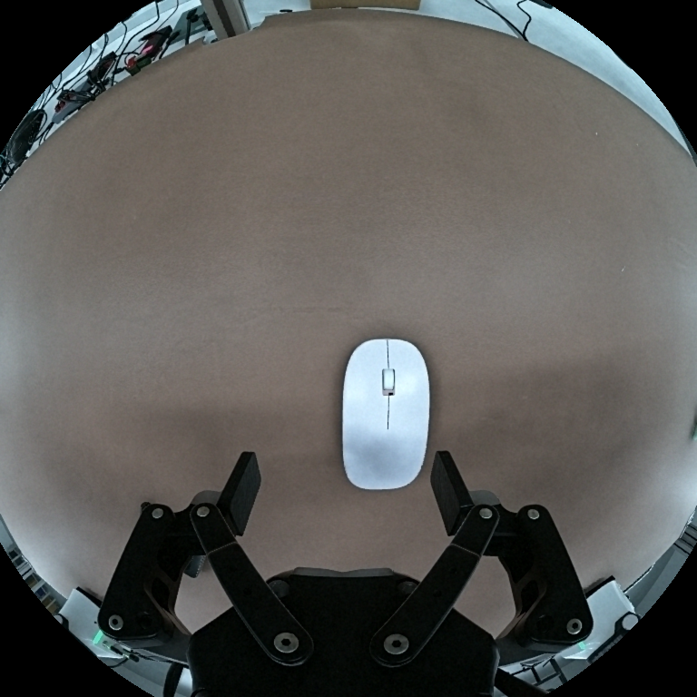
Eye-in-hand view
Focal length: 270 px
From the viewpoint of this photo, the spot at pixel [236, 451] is 20.4 centimeters away.
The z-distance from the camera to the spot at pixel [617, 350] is 19.9 centimeters.
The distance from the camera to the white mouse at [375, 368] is 18.0 centimeters.
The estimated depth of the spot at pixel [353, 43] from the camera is 17.5 centimeters.
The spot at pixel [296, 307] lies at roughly 19.6 centimeters from the camera.
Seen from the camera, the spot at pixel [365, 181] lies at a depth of 19.0 centimeters.
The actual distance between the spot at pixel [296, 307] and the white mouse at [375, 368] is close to 7.3 centimeters.
